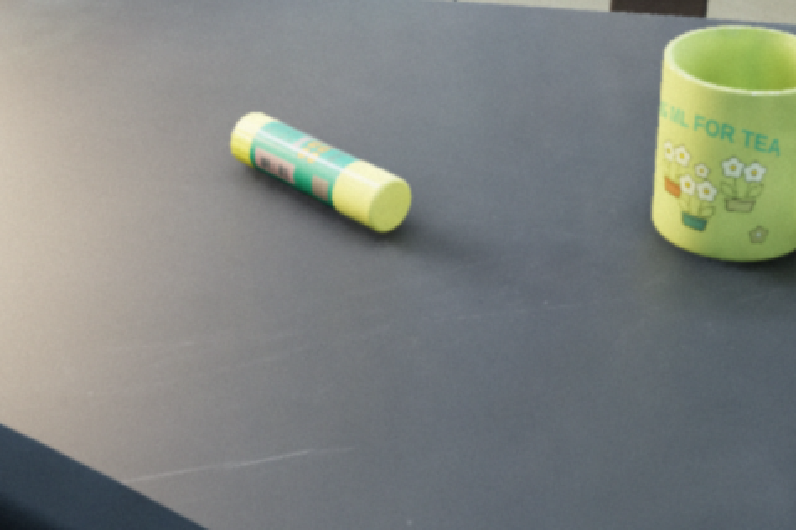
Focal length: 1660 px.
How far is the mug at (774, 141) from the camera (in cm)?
87.7
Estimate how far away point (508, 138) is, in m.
0.973
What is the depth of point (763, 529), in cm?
66.8
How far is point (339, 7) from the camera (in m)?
1.146
